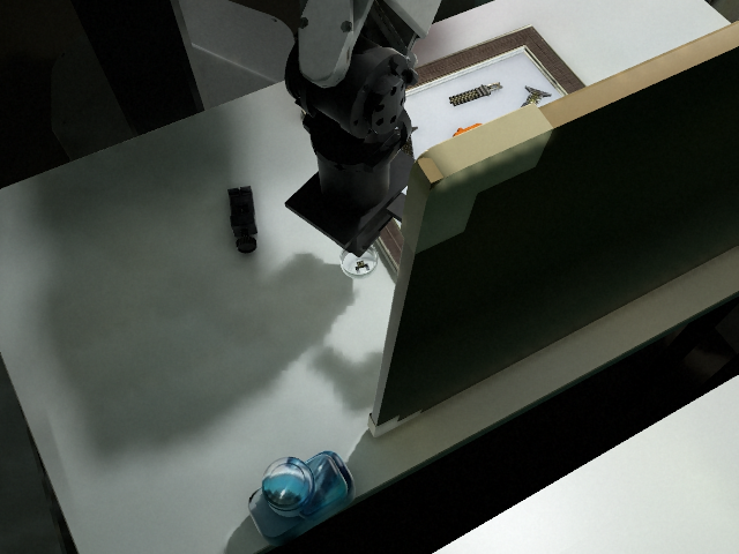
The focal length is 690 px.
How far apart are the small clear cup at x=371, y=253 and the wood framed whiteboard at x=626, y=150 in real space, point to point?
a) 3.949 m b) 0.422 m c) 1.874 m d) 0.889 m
b) 0.422 m
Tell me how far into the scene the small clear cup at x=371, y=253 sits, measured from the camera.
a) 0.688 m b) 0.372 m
a) 0.688 m
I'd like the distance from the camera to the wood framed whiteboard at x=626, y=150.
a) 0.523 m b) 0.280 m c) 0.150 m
b) 0.280 m
